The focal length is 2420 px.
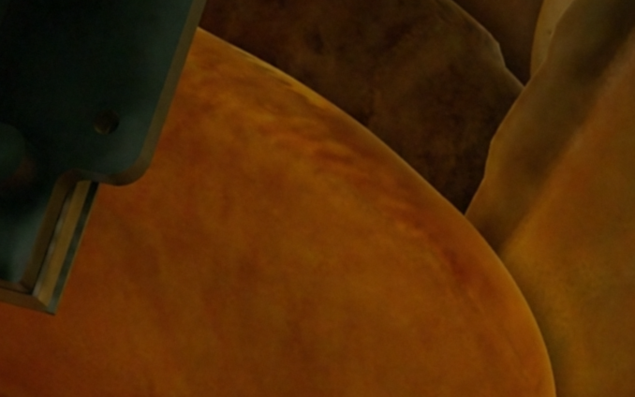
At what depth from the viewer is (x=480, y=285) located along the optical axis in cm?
30.7

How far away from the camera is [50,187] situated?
0.734 feet

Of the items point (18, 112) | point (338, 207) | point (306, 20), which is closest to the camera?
point (18, 112)

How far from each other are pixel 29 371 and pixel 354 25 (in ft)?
0.238

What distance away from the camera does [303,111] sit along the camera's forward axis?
313mm

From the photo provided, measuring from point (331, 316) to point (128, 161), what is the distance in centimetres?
8.8

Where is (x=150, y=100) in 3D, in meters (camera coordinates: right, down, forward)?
(-0.015, -0.009, 0.224)

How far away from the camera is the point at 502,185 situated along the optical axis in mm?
328

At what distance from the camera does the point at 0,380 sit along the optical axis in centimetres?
33.2

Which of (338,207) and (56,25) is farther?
(338,207)

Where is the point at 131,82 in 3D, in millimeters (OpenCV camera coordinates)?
(-17, -11, 225)

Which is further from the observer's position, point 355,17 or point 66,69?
point 355,17

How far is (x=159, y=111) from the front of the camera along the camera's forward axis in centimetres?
22.5

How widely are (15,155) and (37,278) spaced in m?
0.013

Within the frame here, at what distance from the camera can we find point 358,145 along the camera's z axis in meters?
0.313

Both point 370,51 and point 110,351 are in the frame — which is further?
point 370,51

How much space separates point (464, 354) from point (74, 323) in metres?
0.054

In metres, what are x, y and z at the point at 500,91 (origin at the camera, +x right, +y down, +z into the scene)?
(0.027, -0.016, 0.364)

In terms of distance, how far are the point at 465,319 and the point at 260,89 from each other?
0.132 feet

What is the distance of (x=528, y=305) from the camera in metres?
0.325

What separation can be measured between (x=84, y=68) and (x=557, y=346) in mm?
114

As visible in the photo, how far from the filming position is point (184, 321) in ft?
1.033

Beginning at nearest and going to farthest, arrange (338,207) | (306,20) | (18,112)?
(18,112) < (338,207) < (306,20)
